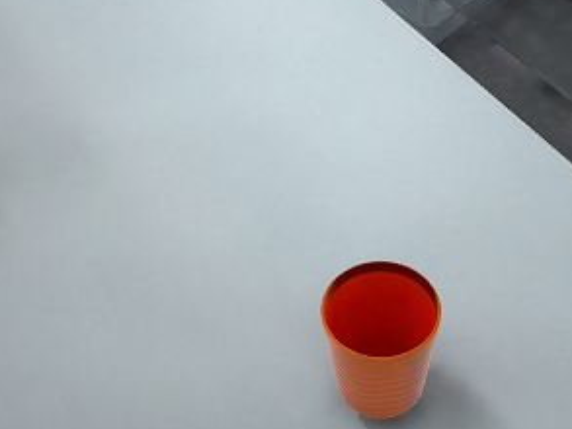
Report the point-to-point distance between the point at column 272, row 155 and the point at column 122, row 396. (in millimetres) 222
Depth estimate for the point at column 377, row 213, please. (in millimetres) 729
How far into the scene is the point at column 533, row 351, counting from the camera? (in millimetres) 646
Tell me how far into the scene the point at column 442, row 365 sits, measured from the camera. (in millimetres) 644
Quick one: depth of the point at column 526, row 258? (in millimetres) 694
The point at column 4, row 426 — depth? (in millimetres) 639
